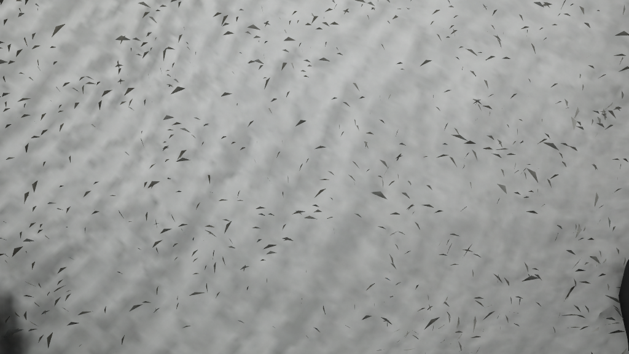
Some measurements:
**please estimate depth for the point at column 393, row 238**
3.2 inches.

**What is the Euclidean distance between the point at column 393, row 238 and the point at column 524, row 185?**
0.7 inches.

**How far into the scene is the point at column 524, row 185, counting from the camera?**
3.2 inches.

